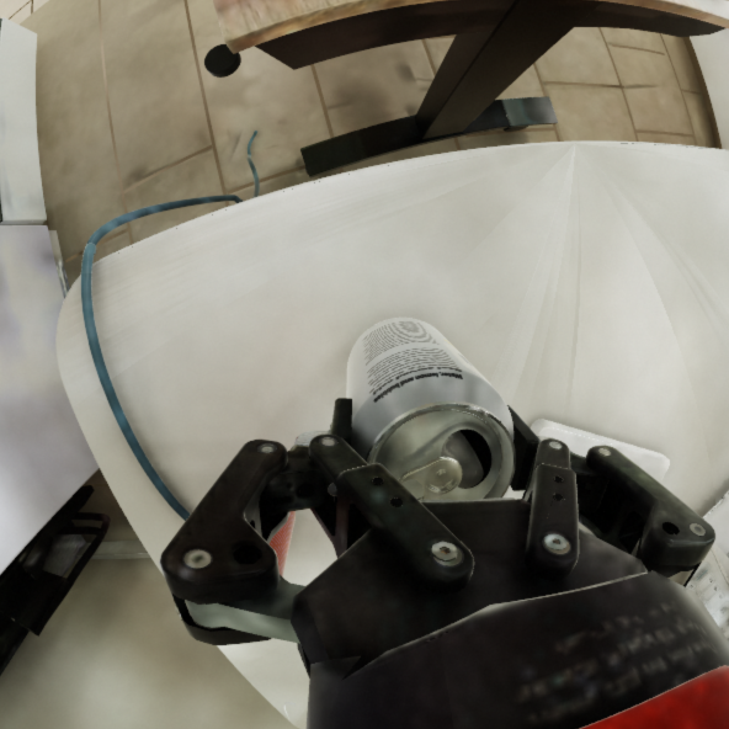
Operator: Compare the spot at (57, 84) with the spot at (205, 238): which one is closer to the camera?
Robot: spot at (205, 238)
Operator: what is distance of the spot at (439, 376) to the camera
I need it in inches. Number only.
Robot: 5.1
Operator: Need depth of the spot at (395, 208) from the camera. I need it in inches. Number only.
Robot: 9.3
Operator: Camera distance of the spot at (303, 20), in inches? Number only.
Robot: 7.8
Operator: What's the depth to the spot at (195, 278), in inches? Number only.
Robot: 9.7
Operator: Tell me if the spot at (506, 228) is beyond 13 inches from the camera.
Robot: No.
